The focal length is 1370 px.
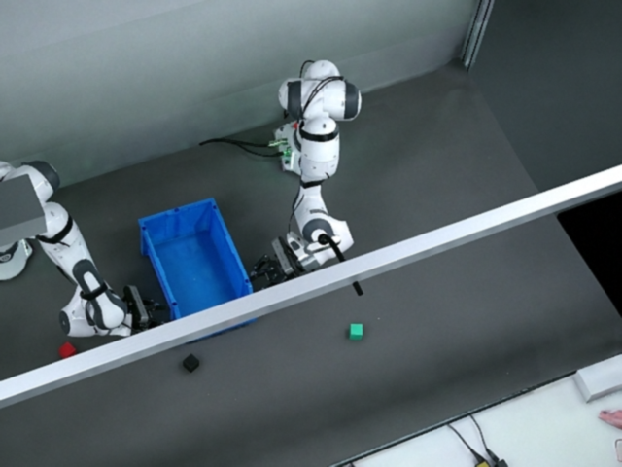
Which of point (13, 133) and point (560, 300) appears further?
point (560, 300)

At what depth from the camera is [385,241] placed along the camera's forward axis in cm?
442.7

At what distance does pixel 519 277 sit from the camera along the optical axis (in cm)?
440.6

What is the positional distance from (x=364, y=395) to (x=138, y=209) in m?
0.947

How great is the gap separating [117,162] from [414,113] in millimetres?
1030

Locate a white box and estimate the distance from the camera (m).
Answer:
(605, 374), 4.196 m

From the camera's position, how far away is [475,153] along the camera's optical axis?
464.3cm

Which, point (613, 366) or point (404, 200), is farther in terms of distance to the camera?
point (404, 200)

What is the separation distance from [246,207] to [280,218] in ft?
0.380

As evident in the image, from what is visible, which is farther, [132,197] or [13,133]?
[132,197]

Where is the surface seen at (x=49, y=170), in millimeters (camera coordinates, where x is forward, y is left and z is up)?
(3668, 700, 168)

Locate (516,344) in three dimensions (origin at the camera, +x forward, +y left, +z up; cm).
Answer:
(427.9, -64.1, -34.7)

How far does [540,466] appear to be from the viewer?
408.5 centimetres

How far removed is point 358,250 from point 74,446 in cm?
109.4

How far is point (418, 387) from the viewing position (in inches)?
164.19

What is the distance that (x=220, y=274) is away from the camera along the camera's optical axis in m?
4.299

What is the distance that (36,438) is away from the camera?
13.017 feet

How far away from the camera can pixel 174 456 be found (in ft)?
13.057
